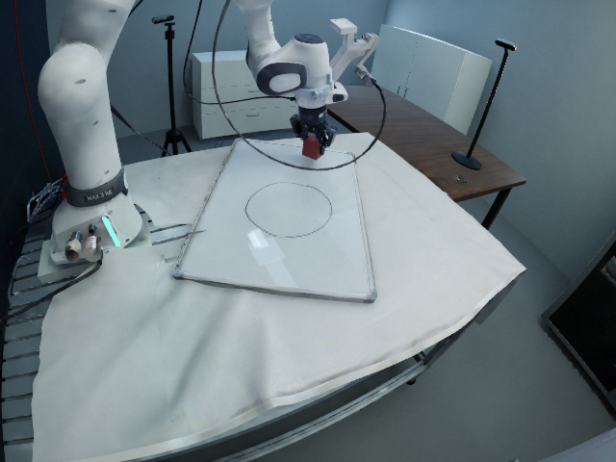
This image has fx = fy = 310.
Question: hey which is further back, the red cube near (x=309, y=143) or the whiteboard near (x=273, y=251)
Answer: The red cube

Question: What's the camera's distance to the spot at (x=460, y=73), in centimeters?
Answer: ~192.6 centimetres

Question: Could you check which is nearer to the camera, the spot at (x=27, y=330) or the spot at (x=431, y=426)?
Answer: The spot at (x=27, y=330)

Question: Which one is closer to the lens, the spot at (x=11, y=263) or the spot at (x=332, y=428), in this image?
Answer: The spot at (x=11, y=263)

